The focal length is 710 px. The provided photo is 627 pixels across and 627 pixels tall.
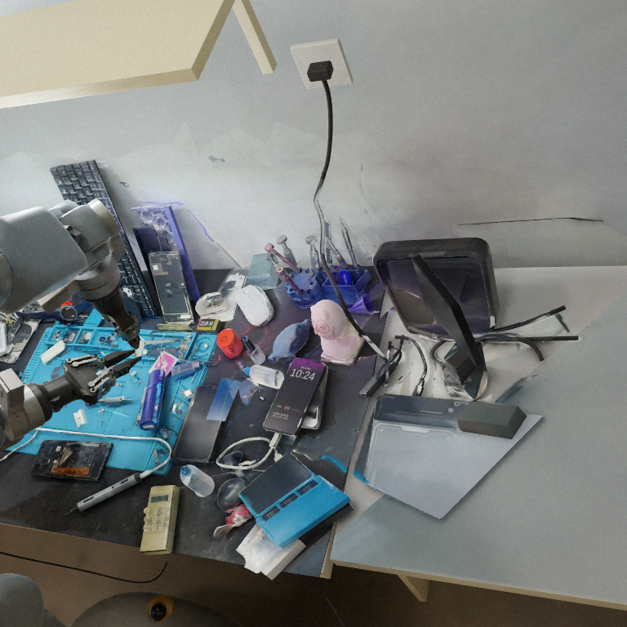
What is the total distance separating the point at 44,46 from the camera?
0.983 meters

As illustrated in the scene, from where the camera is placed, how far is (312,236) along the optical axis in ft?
4.408

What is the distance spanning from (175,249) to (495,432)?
0.734 metres

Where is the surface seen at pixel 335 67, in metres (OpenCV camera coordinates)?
(0.033, -0.358, 1.030)

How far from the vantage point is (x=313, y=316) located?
1206 mm

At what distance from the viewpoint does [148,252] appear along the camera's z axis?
1.449 m

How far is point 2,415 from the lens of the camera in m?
1.128

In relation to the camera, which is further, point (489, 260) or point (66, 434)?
point (66, 434)

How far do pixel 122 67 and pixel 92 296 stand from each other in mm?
340

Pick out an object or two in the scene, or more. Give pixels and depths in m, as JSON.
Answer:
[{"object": "grey panel", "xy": [402, 460], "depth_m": 1.159}, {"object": "open black phone", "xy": [85, 465], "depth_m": 1.349}, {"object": "bright blue box", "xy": [277, 495], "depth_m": 1.145}, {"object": "white mouse", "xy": [257, 317], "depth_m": 1.408}]

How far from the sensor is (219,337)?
4.511 feet

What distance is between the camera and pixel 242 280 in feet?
4.922

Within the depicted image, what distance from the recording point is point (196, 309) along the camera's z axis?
145.6 centimetres

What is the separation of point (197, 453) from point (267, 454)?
14.6 cm

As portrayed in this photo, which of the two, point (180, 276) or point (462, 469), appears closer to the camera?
point (462, 469)

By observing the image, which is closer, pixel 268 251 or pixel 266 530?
pixel 266 530

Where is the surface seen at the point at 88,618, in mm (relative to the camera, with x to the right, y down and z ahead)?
(-541, 733, 1705)

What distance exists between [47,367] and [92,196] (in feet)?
1.353
